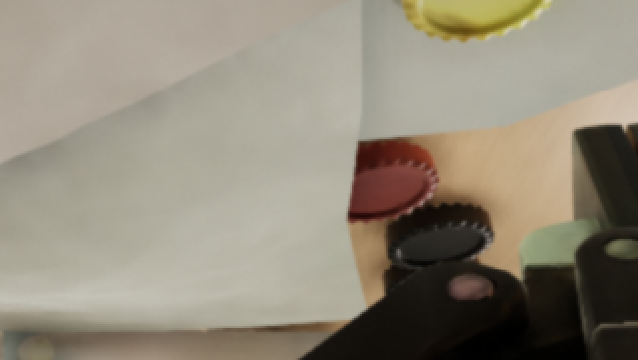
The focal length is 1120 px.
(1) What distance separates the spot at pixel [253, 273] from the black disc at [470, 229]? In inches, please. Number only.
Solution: 2.5
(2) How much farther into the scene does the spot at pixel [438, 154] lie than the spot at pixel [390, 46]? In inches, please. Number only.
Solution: 2.1
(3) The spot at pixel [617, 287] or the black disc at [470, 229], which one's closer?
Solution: spot at pixel [617, 287]
